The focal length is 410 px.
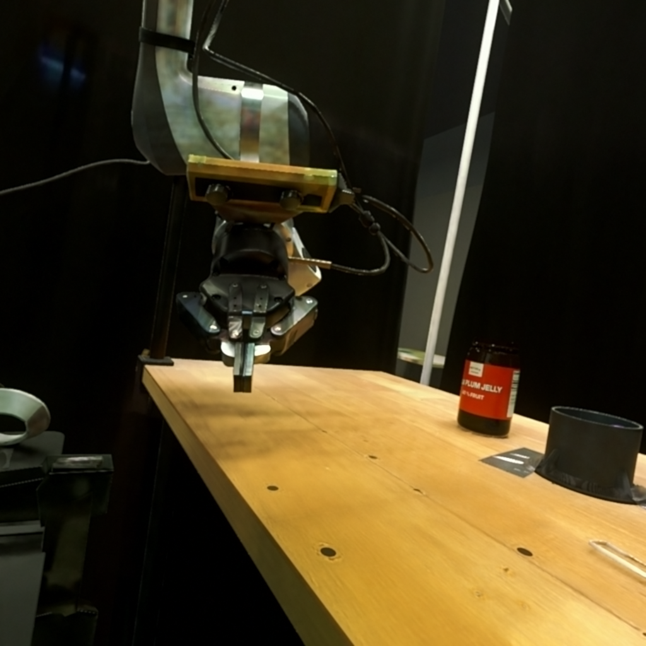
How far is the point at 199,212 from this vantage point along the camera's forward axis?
83.8 centimetres

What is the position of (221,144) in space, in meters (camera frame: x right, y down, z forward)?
(-0.102, -0.180, 0.412)

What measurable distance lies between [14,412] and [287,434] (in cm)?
23.6

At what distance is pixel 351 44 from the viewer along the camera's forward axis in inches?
38.77

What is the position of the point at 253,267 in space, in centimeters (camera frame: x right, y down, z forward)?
(-6.7, -5.4, 39.1)

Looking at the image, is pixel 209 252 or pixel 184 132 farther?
pixel 209 252

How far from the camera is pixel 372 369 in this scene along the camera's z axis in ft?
3.790

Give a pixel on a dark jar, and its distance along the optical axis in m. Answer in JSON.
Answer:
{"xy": [481, 400], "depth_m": 0.548}

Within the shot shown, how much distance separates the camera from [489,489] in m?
0.361

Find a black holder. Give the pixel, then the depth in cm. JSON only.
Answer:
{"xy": [600, 446], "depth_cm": 38.9}

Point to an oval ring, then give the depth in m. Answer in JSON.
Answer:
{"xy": [8, 398], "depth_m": 0.313}

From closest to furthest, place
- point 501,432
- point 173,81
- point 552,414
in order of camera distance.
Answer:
point 173,81, point 552,414, point 501,432

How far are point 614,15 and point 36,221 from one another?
49.06 inches

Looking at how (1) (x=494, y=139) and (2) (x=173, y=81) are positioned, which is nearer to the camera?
(2) (x=173, y=81)

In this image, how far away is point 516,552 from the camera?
0.853 ft

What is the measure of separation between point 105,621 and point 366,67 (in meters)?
1.368

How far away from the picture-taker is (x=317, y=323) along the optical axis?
3.332ft

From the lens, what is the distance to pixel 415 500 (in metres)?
0.315

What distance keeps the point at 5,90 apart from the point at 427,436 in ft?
2.672

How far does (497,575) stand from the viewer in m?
0.233
